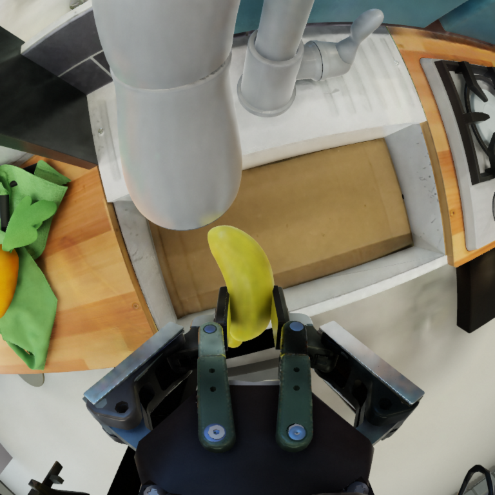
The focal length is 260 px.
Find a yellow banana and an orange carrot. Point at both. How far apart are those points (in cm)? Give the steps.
Yellow banana: at (251, 321), depth: about 15.1 cm
Orange carrot: at (25, 235), depth: about 17.1 cm
Difference across the image: about 21.0 cm
Depth difference = 17.1 - 15.1 = 2.0 cm
Distance = sqrt(difference across the image^2 + depth difference^2) = sqrt(21.0^2 + 2.0^2) = 21.1 cm
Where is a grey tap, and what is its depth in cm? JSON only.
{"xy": [333, 58], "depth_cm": 13.5}
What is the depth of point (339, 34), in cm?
18.2
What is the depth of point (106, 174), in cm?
20.3
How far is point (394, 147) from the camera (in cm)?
27.1
